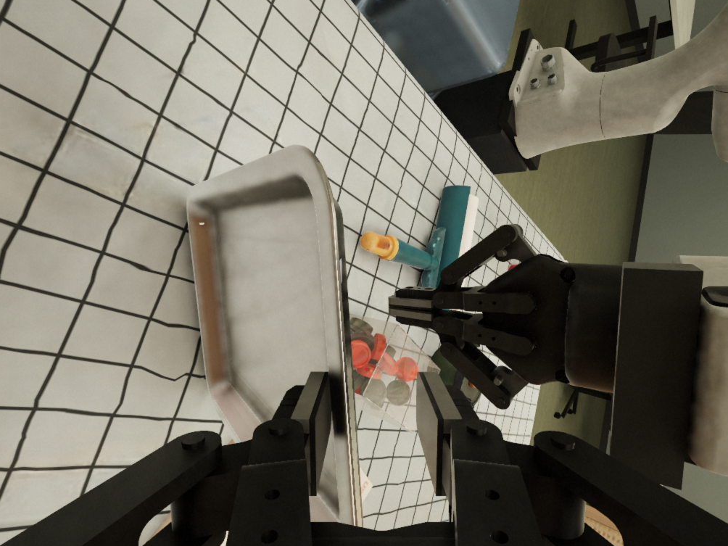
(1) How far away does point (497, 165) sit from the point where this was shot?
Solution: 82.4cm
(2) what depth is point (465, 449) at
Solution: 8.7cm
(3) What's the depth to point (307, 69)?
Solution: 39.4cm
